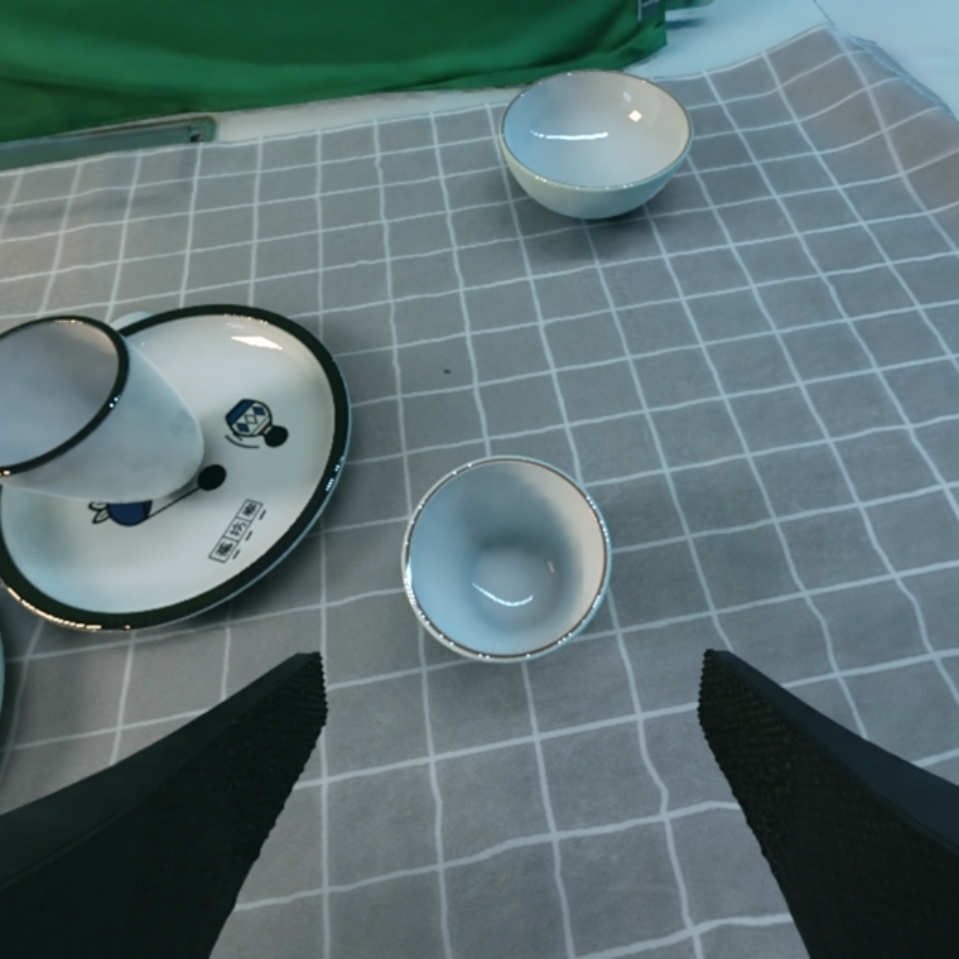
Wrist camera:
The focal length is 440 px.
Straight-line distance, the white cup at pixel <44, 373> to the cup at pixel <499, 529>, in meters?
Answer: Straight line: 0.224 m.
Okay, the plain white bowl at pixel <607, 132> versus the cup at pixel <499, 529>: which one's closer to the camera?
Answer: Closer: the cup
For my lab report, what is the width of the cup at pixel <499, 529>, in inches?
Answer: 2.9 in, roughly.
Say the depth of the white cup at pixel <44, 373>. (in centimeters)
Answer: 20.6 cm, roughly.
